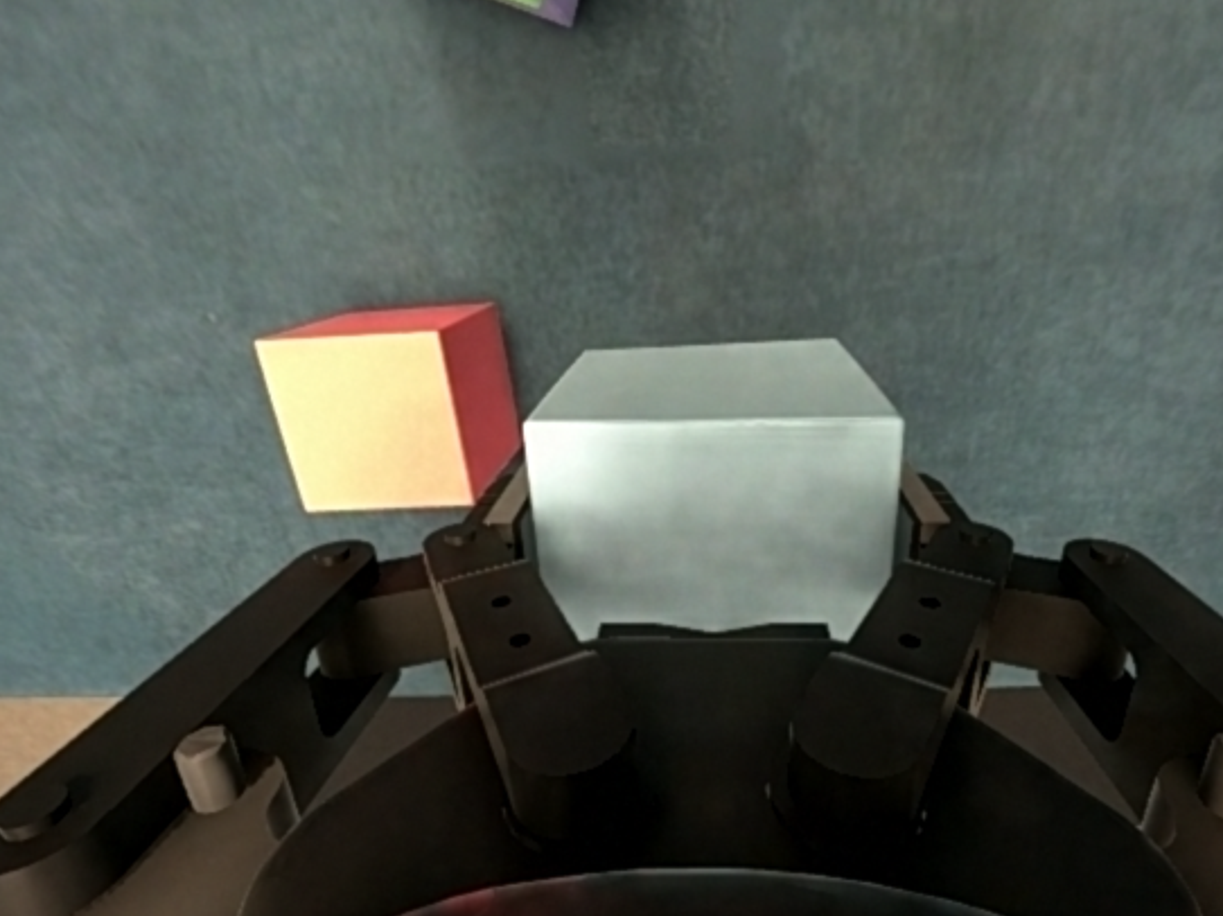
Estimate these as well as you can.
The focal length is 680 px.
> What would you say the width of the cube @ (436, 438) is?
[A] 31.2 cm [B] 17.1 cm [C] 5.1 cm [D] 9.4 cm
D
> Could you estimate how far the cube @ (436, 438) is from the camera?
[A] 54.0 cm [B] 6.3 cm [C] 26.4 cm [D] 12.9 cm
C
